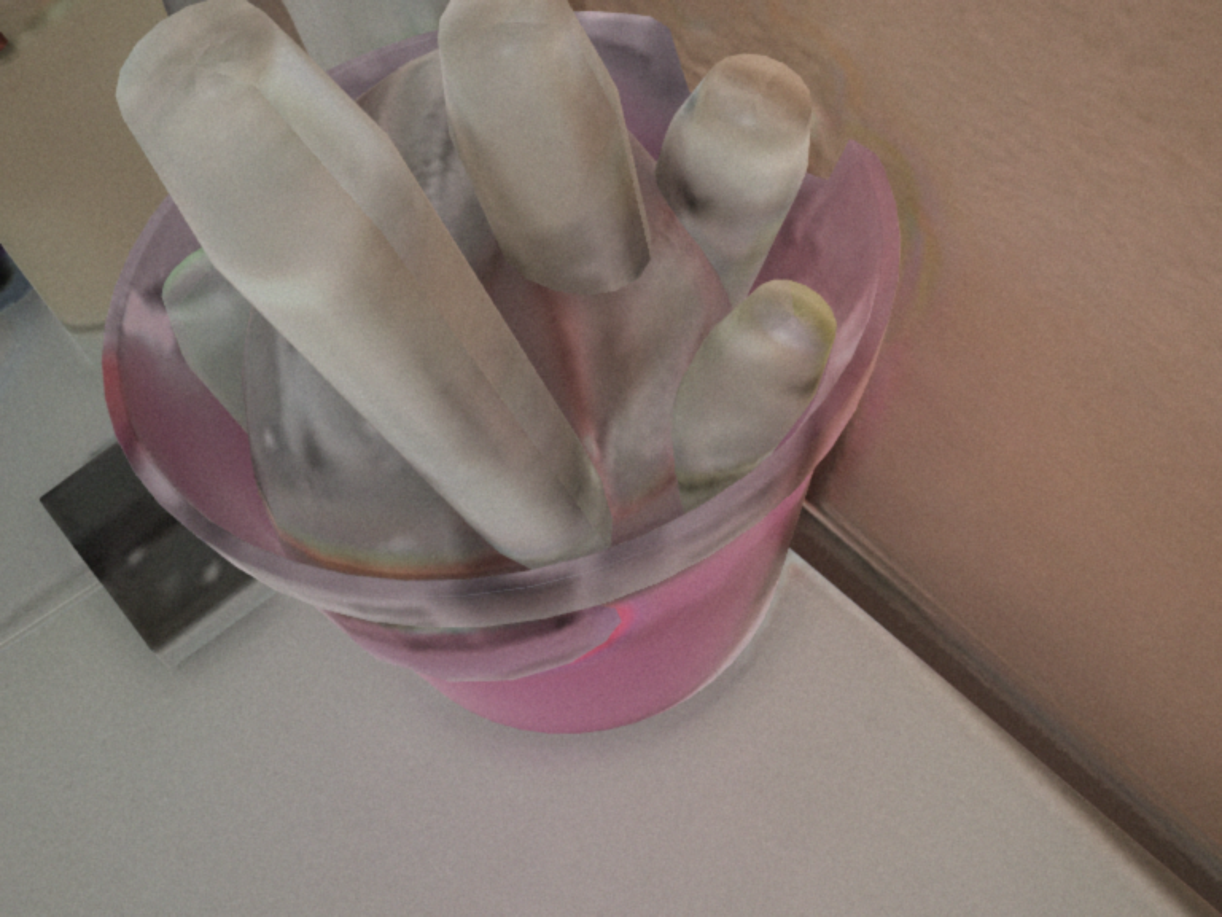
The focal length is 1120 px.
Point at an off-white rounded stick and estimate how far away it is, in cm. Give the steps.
Position in the image: (745, 139)
Opposite edges: (694, 240), (780, 62)
Span in the image = sqrt((780 - 694)**2 + (240 - 62)**2) = 198 px
Physical span ~ 3.1 cm
Distance from the camera = focal length * physical span / span in the image = 1120 * 3.1 / 198 = 17.5 cm
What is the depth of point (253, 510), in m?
0.20
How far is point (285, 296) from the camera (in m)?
0.10
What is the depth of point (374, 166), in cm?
9.6
